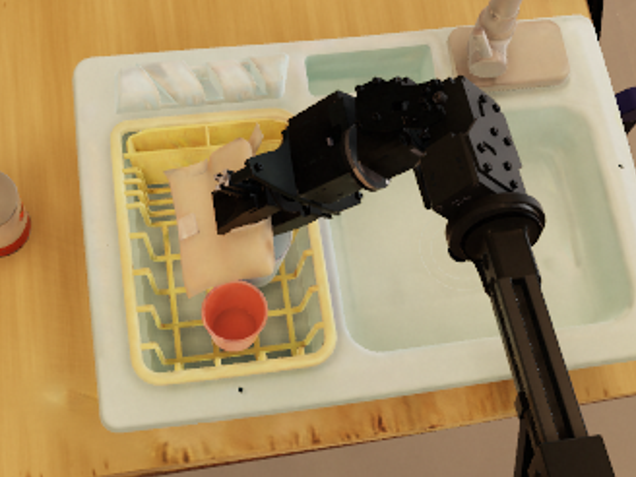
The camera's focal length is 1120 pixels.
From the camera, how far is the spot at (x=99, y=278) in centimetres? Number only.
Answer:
74.7
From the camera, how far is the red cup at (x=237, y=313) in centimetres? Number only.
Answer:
79.0
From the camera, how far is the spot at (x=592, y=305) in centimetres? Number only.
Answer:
82.7
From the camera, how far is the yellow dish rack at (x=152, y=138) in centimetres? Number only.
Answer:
78.4
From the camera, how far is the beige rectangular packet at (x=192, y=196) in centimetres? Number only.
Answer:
70.7
